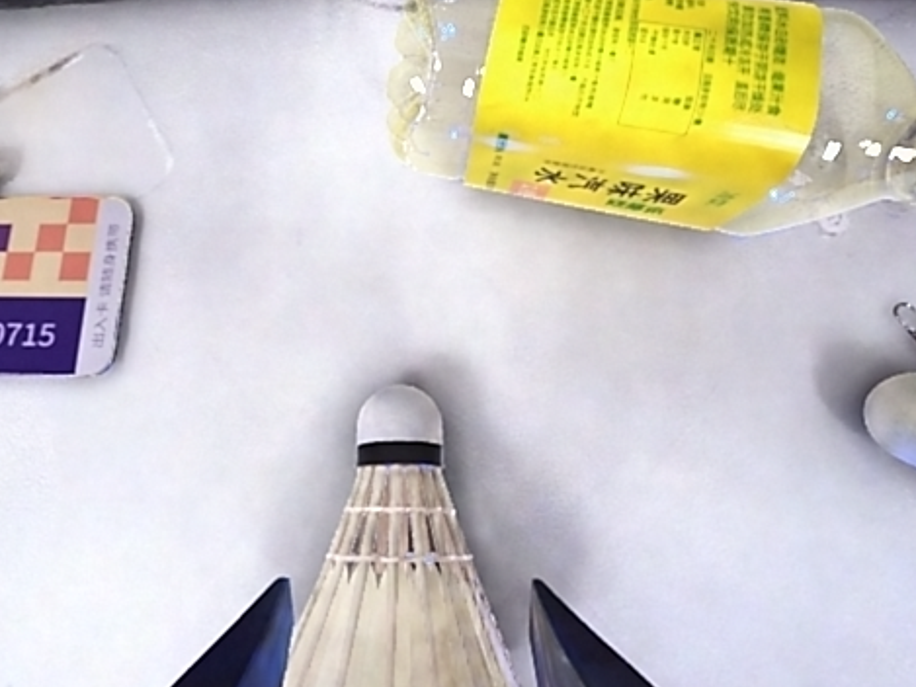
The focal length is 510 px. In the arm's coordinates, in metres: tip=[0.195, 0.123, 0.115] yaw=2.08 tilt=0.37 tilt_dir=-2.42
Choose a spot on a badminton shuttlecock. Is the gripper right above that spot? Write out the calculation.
Badminton shuttlecock: at (411, 629)
Spot straight below the gripper: (417, 556)
Error right in the image ≈ -0.001 m
Error up in the image ≈ -0.012 m
Image right, in the arm's axes = (cos(yaw), sin(yaw)) = (cos(2.08), sin(2.08)) = (-0.487, 0.873)
Image up, in the arm's axes = (-sin(yaw), cos(yaw)) = (-0.873, -0.487)
Move = error right × image right + error up × image up = -0.001 × (-0.487, 0.873) + (-0.012) × (-0.873, -0.487) = (0.011, 0.005) m
Target = tip + move = (0.195, 0.123) + (0.011, 0.005) = (0.206, 0.128) m
Length of the move = √(0.011² + 0.005²) = 0.012 m
Lined up (within 0.02 m)? 0.012 < 0.02, so yes
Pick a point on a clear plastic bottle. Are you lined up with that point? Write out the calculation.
Clear plastic bottle: at (596, 100)
Spot straight below the gripper: (417, 556)
Error right in the image ≈ 0.046 m
Error up in the image ≈ 0.111 m
Image right, in the arm's axes = (cos(yaw), sin(yaw)) = (cos(2.08), sin(2.08)) = (-0.487, 0.873)
Image up, in the arm's axes = (-sin(yaw), cos(yaw)) = (-0.873, -0.487)
Move = error right × image right + error up × image up = 0.046 × (-0.487, 0.873) + 0.111 × (-0.873, -0.487) = (-0.119, -0.014) m
Target = tip + move = (0.195, 0.123) + (-0.119, -0.014) = (0.076, 0.109) m
Length of the move = √((-0.119)² + (-0.014)²) = 0.120 m
Lined up (within 0.02 m)? 0.120 ≥ 0.02, so no
